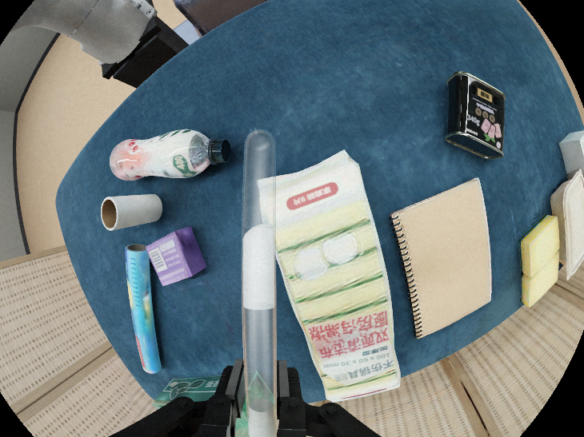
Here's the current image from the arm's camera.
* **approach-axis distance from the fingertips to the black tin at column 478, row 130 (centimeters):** 7.3
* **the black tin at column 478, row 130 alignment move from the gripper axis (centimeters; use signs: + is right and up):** (26.3, 21.1)
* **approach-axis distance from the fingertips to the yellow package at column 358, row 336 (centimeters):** 10.4
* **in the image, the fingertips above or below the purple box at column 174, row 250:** below
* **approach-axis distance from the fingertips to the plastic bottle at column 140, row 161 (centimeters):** 15.7
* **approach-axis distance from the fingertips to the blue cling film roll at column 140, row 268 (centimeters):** 20.4
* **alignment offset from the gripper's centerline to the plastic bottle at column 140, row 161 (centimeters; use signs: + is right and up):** (-18.3, 17.8)
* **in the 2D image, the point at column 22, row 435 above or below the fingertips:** below
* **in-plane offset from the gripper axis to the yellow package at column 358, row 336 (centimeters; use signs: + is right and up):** (10.5, -4.0)
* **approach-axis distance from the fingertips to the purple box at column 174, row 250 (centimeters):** 17.3
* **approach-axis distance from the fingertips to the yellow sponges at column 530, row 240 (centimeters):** 7.2
